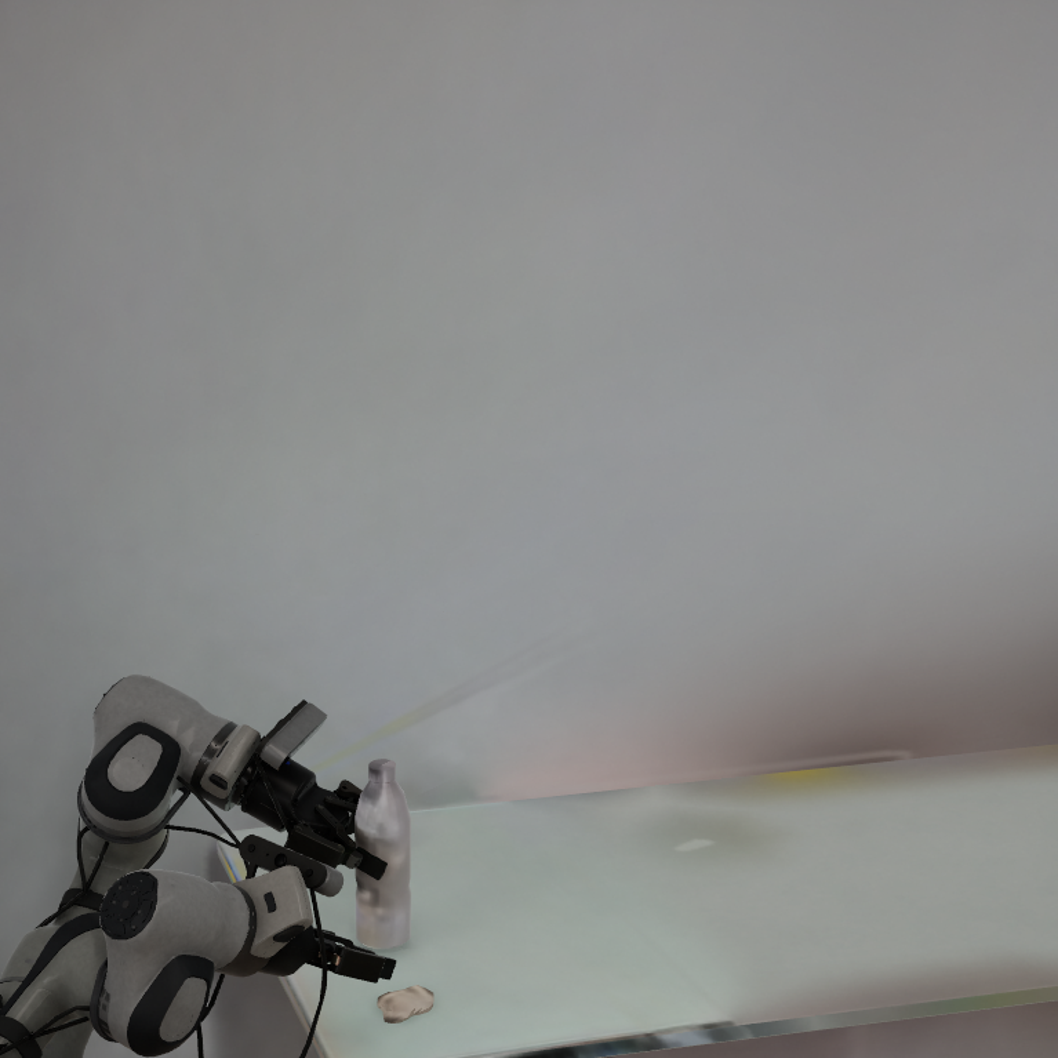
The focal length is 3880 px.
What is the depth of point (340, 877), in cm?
386.6
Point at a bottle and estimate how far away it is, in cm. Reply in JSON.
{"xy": [382, 818], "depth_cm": 416.5}
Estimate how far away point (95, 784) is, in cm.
414.6
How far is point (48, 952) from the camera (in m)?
3.82
